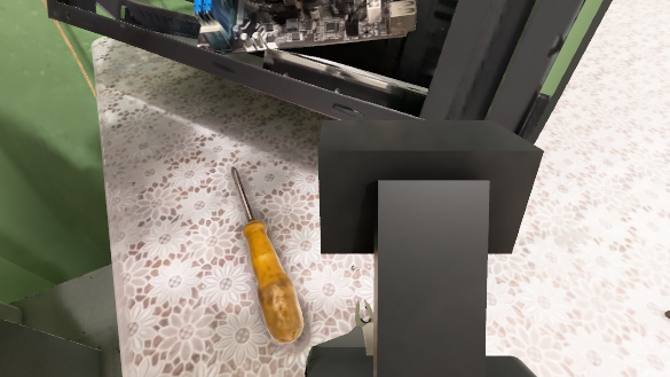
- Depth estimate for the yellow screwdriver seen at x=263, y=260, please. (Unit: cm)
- Around 22.1 cm.
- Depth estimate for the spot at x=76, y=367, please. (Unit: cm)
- Around 57.1 cm.
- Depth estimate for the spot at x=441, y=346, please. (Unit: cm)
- Around 5.7 cm.
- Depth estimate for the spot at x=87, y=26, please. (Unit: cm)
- Around 25.6 cm.
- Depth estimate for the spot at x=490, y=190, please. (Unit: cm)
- Around 6.1 cm.
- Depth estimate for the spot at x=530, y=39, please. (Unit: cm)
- Around 14.2 cm.
